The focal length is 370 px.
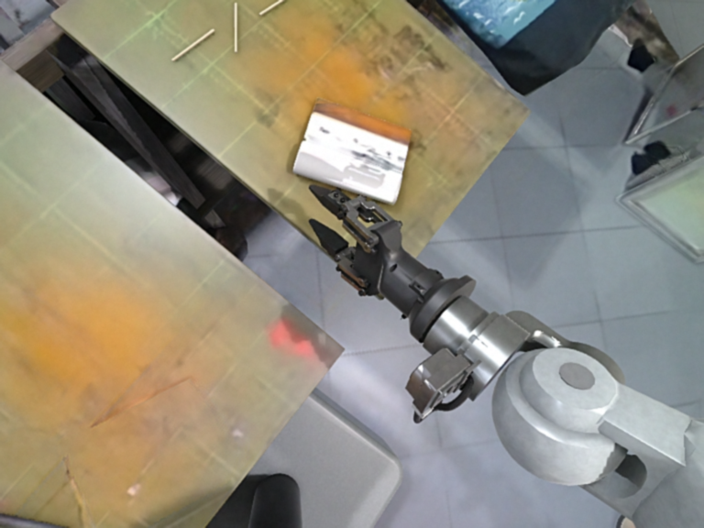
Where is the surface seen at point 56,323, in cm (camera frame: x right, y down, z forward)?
(-35.6, 7.1, 44.5)

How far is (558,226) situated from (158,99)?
164.2 cm

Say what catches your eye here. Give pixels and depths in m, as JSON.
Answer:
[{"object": "rectangular block", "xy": [336, 154], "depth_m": 0.515}]

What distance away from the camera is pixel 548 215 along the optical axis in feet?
5.387

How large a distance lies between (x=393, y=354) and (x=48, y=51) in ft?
4.159

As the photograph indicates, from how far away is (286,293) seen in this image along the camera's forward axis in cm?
140.3

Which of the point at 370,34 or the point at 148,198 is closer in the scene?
the point at 148,198

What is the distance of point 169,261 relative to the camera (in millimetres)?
477

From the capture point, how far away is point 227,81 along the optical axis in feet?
1.738

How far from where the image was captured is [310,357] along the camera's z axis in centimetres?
48.8

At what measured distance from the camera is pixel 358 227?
345mm

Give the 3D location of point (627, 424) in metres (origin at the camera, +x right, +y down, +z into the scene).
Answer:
(0.174, 0.102, 0.234)

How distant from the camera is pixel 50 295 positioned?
0.449 m

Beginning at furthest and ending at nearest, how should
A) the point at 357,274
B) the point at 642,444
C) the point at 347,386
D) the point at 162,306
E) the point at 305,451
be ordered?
the point at 347,386
the point at 305,451
the point at 162,306
the point at 357,274
the point at 642,444

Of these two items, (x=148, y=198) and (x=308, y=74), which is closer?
(x=148, y=198)

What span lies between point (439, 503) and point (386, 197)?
4.398 feet

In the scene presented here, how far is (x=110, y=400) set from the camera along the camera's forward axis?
1.450ft

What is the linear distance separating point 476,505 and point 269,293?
138.9cm
